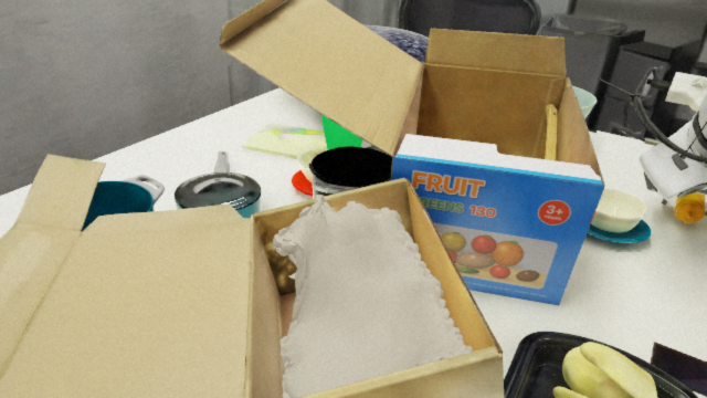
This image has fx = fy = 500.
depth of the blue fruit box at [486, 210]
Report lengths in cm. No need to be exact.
The camera is 51 cm from the blue fruit box at [486, 210].

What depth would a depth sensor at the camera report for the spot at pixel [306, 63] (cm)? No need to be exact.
The depth is 55 cm.

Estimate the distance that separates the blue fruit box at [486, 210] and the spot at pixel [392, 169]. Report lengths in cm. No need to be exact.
They're about 10 cm apart.

